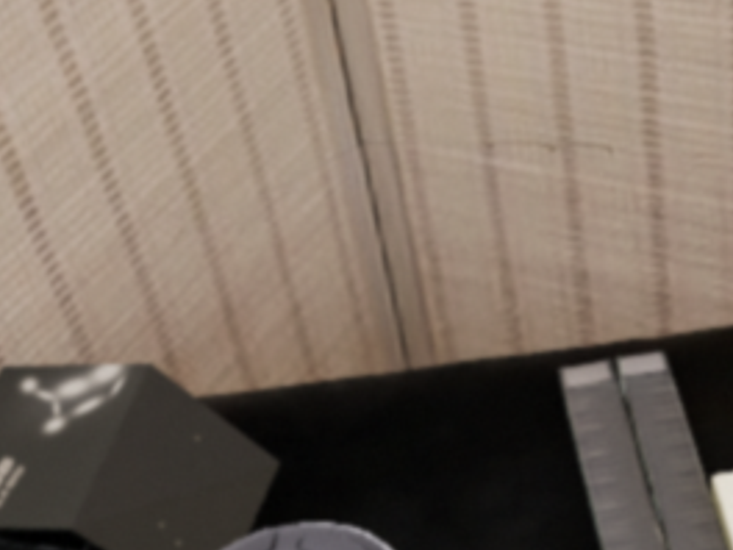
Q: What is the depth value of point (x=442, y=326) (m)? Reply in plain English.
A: Its depth is about 1.55 m.
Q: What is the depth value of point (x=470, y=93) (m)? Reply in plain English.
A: Its depth is about 1.33 m.
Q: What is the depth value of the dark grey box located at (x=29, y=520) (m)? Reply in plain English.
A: Its depth is about 0.84 m.
